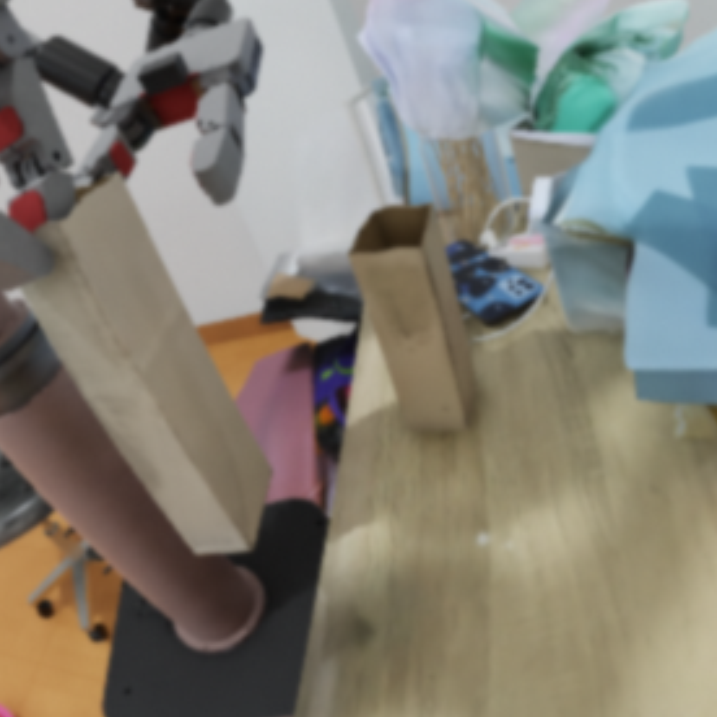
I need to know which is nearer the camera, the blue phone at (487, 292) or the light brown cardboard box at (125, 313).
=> The light brown cardboard box.
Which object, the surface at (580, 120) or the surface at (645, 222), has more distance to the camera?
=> The farther one is the surface at (580, 120).
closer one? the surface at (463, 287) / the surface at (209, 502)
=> That's the surface at (209, 502).
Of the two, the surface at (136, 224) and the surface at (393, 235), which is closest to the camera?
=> The surface at (136, 224) is nearer the lens.
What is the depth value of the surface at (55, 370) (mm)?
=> Estimated at 626 mm.
